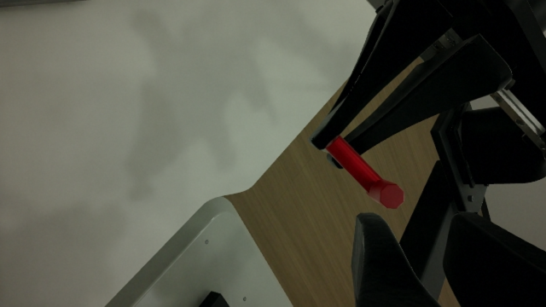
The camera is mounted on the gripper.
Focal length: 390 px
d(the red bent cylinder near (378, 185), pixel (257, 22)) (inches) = 12
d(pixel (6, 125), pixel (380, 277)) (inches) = 9
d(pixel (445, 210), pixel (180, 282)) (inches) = 18
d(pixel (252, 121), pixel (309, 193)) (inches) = 51
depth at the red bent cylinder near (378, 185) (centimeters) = 15
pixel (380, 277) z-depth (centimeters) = 8
